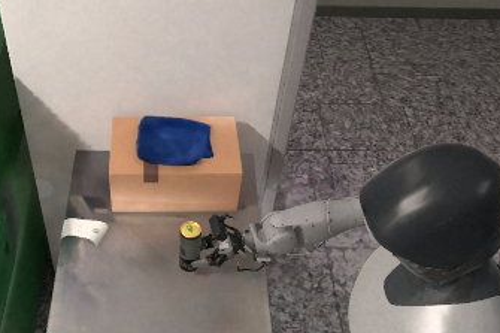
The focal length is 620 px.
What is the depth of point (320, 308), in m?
2.693
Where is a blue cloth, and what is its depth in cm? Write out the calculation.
Location: (173, 148)
Endpoints: (136, 138), (210, 144)
Apparent size = sqrt((210 - 136)^2 + (144 - 138)^2) = 74 px
Physical size: about 22.0 cm
Distance from the camera = focal length * physical size / apparent size = 620 * 22.0 / 74 = 184.3 cm
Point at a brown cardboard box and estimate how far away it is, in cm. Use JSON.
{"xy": [141, 184], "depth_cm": 180.9}
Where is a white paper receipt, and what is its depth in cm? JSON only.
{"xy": [85, 226], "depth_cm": 183.5}
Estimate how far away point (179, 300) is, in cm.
169.6
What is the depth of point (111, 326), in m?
1.643
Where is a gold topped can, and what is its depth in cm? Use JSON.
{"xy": [191, 232], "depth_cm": 160.3}
